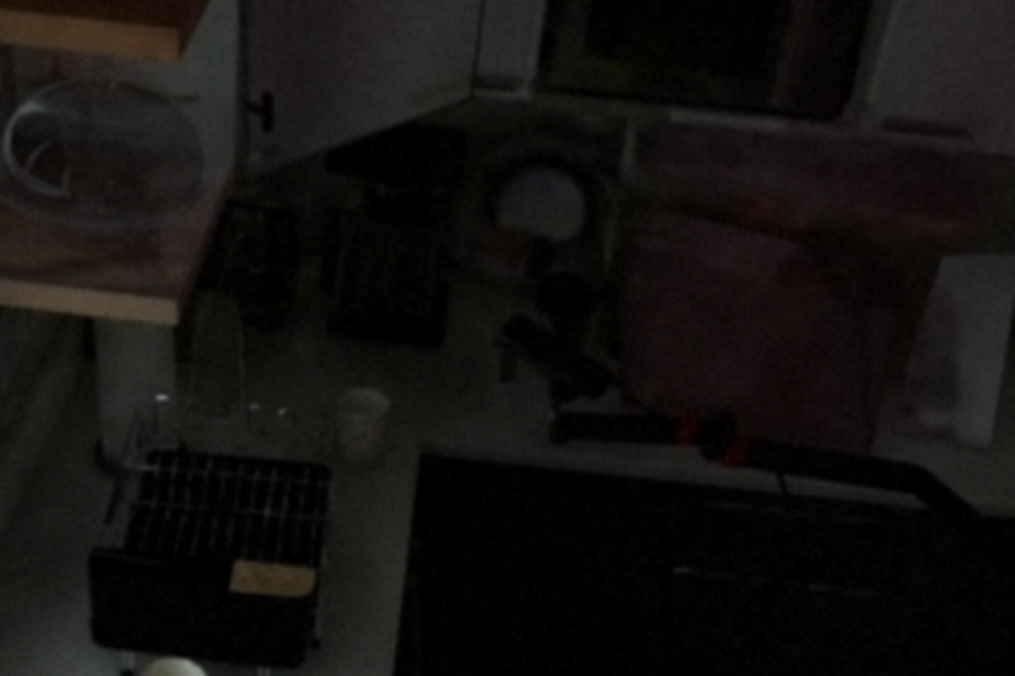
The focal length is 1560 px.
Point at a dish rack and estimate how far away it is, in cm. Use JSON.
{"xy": [215, 488], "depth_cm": 247.3}
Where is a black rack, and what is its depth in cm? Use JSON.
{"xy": [164, 581], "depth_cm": 214.2}
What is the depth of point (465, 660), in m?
3.095
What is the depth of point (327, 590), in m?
2.378
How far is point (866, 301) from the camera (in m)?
2.594
